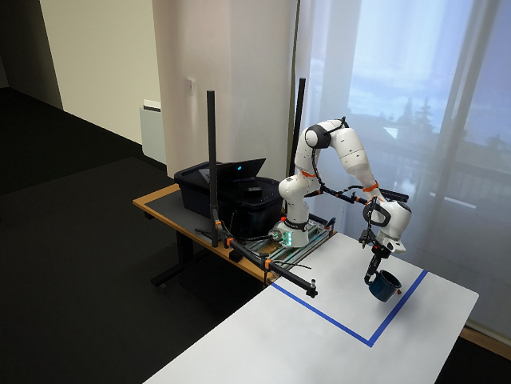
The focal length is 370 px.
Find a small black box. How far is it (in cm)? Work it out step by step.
Position in the image: (251, 189)
Edge pixels: (238, 190), (262, 190)
Size in pixels = 262 - 238 = 24 px
Actual size ≈ 14.1 cm
Depth = focal length · actual size / size in pixels = 370 · 14.1 / 24 = 217.4 cm
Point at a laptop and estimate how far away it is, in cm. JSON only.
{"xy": [223, 169], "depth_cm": 207.6}
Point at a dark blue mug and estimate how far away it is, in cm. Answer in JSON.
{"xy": [389, 286], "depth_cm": 149.5}
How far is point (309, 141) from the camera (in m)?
1.555
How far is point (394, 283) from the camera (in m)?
1.565
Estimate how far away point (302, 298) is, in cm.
167.4
